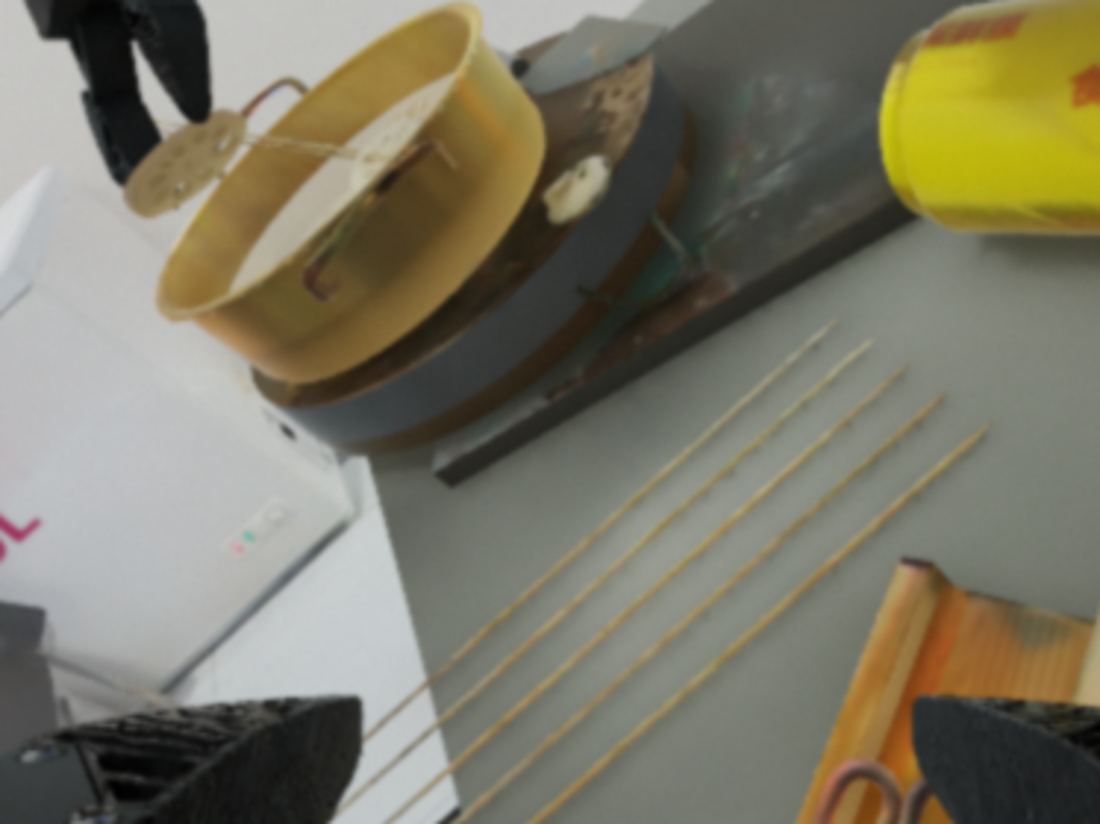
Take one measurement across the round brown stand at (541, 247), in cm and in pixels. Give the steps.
Physical size ≈ 34.7 cm
Edge pixels: (339, 453), (685, 103)
Apparent size = √((685 − 339)² + (453 − 103)²) = 492 px
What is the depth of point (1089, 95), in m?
0.375
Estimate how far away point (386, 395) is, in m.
0.621
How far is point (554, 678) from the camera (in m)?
0.481
